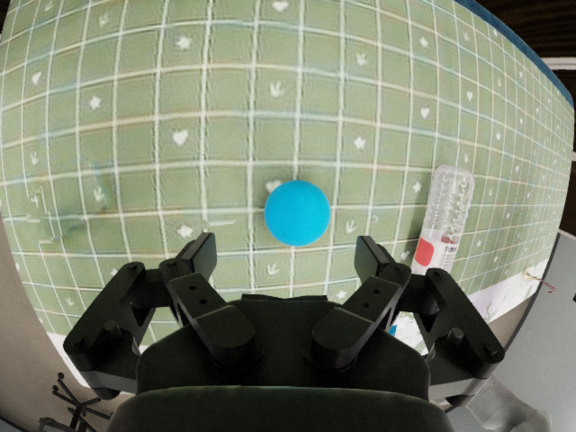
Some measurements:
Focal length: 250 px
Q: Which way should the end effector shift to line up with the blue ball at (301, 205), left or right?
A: right
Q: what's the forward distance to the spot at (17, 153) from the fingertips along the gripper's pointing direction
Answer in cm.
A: 4.4 cm
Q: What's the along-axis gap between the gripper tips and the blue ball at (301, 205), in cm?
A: 5.9 cm
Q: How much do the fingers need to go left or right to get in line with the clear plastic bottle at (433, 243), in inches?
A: 7.3 in to the right
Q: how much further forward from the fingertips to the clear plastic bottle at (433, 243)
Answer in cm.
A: 11.3 cm
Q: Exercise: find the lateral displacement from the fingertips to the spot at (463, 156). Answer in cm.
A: 26.3 cm to the right
